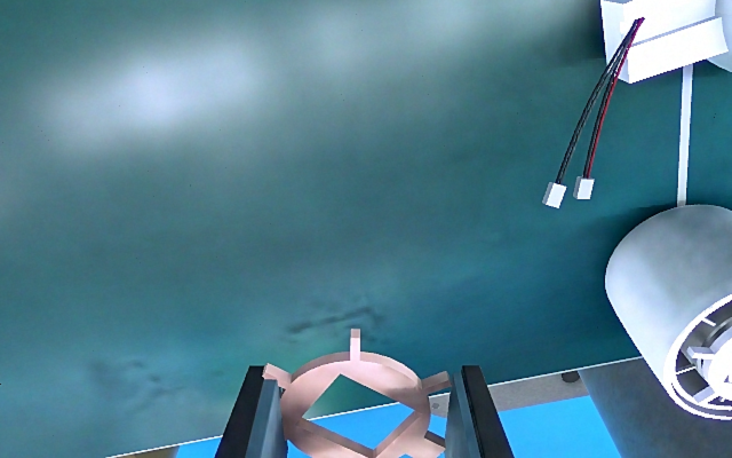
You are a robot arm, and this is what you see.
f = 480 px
Query: Operator question: how far should I jog the arm left/right and up/down to center on the white fan housing at (667, 31) in cm?
Result: right 8.4, up 8.2
Query: How far does the hand have to reach forward to get level with the white fan housing at (667, 31) in cm? Leave out the unit.
Result: 5.9
